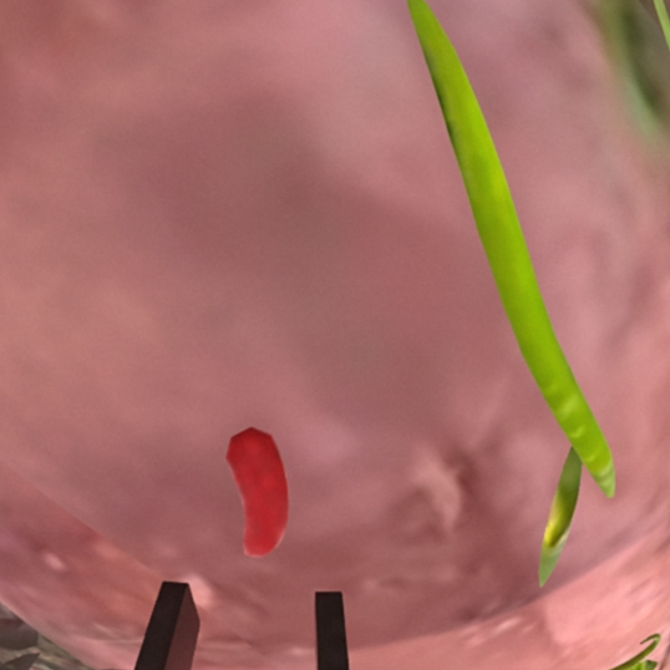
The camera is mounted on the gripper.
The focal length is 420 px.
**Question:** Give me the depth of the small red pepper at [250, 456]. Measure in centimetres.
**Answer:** Roughly 12 cm

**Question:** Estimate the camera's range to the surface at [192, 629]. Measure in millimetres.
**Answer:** Roughly 89 mm

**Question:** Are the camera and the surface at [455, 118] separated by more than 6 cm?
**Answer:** Yep

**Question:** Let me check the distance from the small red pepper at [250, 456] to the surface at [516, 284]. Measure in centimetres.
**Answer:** Roughly 9 cm

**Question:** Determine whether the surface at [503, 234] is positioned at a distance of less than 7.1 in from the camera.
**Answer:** Yep

